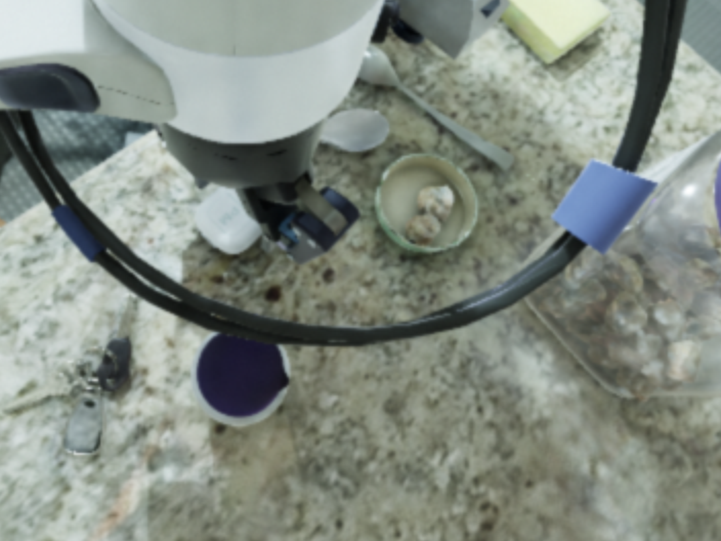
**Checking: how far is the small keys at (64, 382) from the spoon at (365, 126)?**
27.5cm.

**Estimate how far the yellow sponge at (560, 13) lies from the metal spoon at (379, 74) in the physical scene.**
16.9cm.

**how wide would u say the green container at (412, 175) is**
7.8cm.

